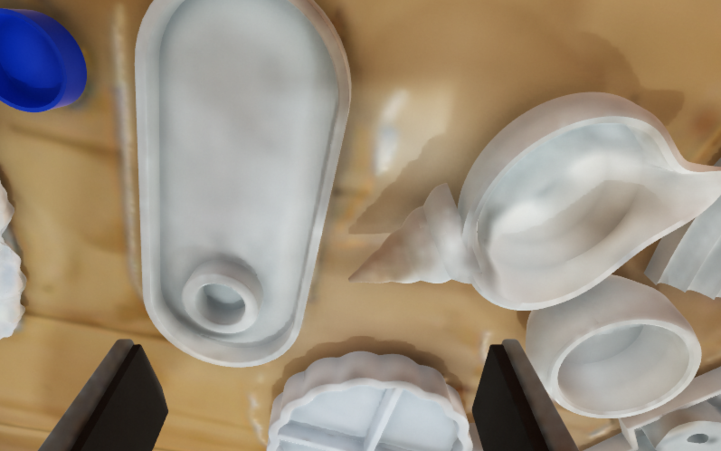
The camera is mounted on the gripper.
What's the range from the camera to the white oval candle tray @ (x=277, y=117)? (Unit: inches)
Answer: It's about 5.4 inches away.
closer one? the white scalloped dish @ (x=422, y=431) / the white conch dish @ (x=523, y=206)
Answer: Pretty sure it's the white conch dish.
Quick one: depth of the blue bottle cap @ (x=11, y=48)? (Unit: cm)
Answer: Looks like 13.1 centimetres.
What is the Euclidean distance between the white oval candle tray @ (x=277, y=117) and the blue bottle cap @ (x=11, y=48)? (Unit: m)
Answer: ~0.092 metres
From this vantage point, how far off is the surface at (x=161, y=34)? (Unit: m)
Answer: I'd estimate 0.126 metres.
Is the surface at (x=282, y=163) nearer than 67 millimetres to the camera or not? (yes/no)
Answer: No
